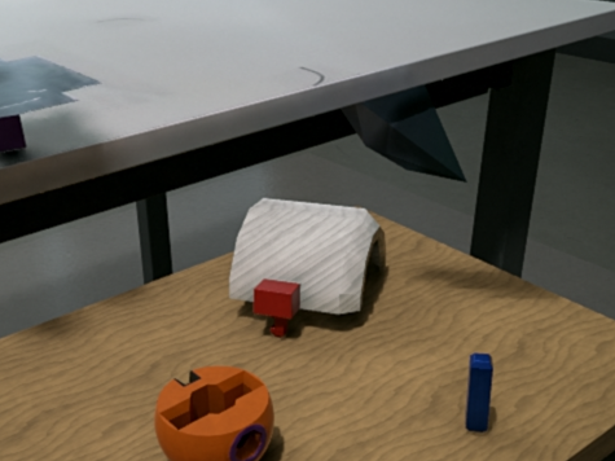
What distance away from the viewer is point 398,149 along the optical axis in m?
0.577

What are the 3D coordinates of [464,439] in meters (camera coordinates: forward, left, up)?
(0.340, -0.065, -0.087)

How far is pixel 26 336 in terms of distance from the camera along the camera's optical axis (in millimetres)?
416

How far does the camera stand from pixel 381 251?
0.458 meters

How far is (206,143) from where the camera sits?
0.460 meters

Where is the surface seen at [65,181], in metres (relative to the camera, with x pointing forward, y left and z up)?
(0.411, 0.124, 0.025)

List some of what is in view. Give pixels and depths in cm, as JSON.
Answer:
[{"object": "pin", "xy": [480, 364], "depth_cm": 32.8}, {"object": "curved white cover", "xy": [304, 272], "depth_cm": 40.8}, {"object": "orange rounded hub", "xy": [212, 420], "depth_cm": 30.7}]

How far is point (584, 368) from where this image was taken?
0.384m

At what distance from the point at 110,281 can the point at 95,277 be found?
0.045m

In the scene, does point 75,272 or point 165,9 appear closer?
point 165,9

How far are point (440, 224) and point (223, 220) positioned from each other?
21.99 inches

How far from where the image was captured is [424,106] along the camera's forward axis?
0.579 meters

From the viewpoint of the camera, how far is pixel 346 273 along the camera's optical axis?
40.5cm

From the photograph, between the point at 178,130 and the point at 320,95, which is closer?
the point at 178,130

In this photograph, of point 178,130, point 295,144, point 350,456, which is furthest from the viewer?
point 295,144

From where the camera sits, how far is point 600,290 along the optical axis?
69.09 inches

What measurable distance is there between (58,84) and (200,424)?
0.972 ft

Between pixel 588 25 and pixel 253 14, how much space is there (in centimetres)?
27.9
